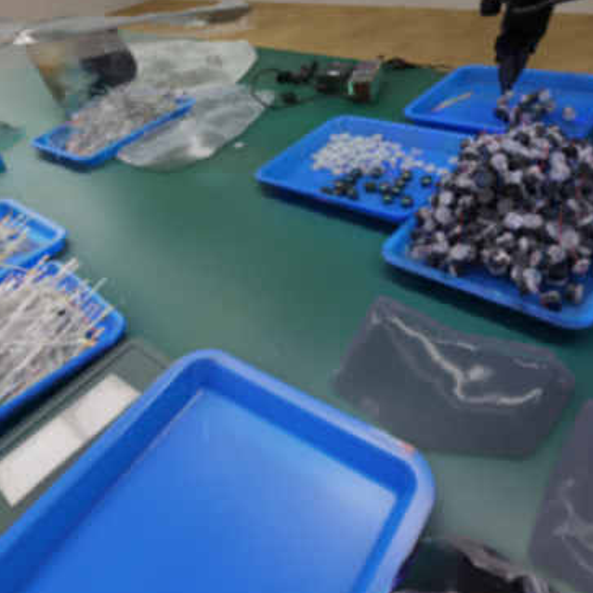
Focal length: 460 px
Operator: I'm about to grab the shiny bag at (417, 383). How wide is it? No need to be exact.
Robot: About 5 in
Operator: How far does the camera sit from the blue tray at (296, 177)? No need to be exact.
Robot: About 32 in
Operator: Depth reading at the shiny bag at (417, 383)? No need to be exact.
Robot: About 18 in
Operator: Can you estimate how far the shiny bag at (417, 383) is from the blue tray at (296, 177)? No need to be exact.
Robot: About 19 in
